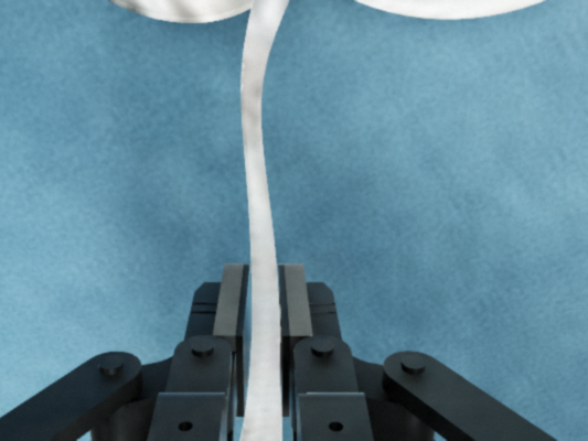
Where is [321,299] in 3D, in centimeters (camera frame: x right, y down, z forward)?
(0.7, 1.9, 19.0)

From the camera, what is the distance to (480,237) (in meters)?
0.290

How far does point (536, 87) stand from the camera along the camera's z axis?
0.266 meters

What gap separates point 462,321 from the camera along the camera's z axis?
0.306m

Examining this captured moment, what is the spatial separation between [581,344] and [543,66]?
0.117 meters

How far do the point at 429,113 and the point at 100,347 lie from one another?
15.6 centimetres

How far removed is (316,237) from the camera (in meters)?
0.287

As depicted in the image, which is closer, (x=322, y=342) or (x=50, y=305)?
(x=322, y=342)

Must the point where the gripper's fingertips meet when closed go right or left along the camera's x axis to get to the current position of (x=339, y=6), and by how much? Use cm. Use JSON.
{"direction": "right", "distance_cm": 2.2}

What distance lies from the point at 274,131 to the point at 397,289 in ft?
0.262

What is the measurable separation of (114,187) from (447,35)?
12.7cm

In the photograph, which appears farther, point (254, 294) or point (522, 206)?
point (522, 206)

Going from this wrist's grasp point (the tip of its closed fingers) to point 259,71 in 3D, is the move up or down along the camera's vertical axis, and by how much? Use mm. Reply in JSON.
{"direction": "up", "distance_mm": 54}

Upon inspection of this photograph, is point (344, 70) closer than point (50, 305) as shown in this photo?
Yes

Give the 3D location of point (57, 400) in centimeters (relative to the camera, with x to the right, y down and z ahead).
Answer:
(-4.5, 3.4, 14.5)

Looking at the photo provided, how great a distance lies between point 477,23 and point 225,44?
8.3 centimetres

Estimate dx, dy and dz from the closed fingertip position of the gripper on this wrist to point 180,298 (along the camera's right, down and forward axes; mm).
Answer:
(-36, 7, 96)

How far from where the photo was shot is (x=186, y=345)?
162mm

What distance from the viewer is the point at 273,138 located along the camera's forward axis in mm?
270

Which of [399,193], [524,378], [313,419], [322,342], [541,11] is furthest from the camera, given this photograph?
[524,378]

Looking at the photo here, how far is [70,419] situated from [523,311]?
0.211 metres

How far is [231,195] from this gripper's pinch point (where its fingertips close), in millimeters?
87

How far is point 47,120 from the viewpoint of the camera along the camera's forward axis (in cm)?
26.4

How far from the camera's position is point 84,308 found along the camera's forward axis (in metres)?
0.296

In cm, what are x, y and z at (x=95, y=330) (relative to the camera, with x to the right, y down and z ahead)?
(-7.8, 4.3, 30.0)

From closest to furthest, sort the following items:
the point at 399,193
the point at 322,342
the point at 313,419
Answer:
the point at 313,419 < the point at 322,342 < the point at 399,193

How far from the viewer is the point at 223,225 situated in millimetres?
283
